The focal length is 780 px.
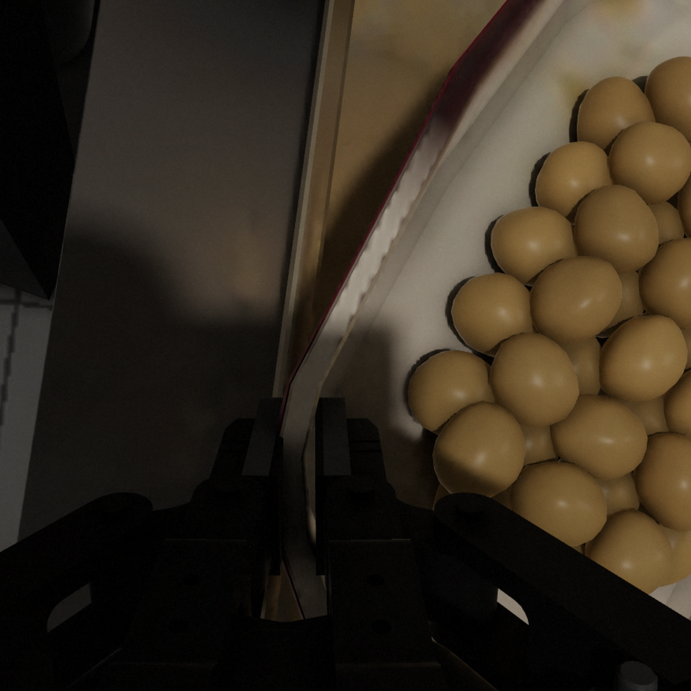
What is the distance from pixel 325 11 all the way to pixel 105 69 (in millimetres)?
134

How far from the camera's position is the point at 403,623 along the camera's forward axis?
99 millimetres

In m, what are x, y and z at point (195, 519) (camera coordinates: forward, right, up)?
(0.128, -0.025, -0.029)

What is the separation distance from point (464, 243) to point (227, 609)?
15.5cm

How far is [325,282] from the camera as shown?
410 millimetres

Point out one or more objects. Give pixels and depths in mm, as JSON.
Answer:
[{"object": "dough ball", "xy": [546, 379], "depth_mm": 198}]

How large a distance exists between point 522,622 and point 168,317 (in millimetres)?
292

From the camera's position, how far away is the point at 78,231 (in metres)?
0.388

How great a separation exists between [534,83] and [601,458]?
0.386 ft

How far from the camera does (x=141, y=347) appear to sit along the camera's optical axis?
0.389 meters

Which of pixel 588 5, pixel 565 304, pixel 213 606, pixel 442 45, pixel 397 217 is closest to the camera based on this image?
pixel 213 606

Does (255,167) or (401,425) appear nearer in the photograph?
(401,425)

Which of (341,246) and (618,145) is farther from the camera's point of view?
(341,246)

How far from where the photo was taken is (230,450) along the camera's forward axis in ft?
0.525

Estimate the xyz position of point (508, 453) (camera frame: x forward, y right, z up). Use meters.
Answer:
(0.197, 0.041, -0.027)

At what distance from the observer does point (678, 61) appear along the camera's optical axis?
22.5cm

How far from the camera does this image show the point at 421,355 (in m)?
0.226

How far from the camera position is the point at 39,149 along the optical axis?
2.433 feet
